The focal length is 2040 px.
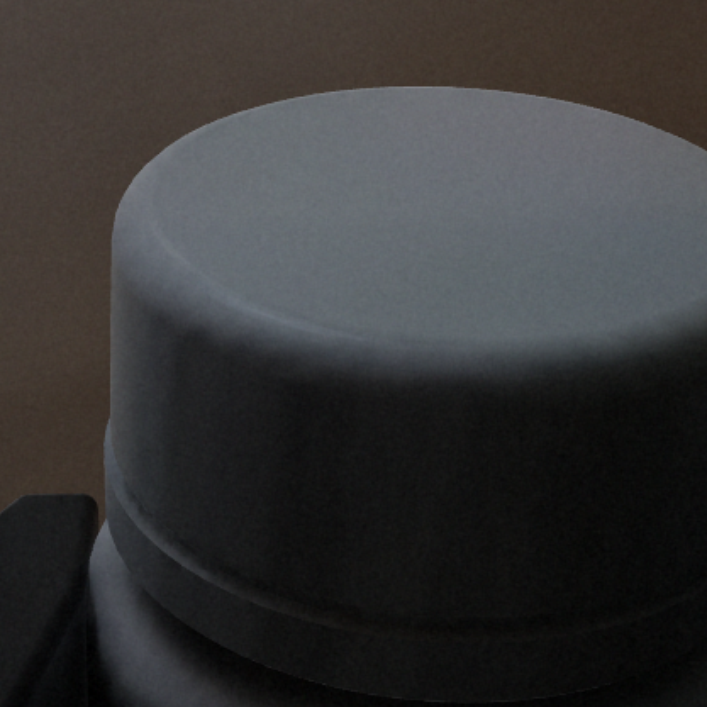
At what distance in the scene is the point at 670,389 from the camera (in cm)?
7.9

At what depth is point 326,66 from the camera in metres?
0.296

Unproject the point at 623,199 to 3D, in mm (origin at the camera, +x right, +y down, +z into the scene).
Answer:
(12, -7, 89)

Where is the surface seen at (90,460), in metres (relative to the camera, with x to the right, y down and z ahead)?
(-0.034, 0.014, 0.267)

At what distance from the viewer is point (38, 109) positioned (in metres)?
0.296

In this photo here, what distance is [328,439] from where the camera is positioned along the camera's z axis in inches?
3.07

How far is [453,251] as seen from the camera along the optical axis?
8.4cm

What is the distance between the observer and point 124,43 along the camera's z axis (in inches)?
11.84

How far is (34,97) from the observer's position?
11.68 inches

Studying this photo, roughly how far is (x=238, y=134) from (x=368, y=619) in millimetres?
25

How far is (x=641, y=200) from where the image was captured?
0.089 metres

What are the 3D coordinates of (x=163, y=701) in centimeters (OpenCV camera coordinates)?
(-0.8, 1.5, 8.8)

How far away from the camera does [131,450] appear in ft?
0.285
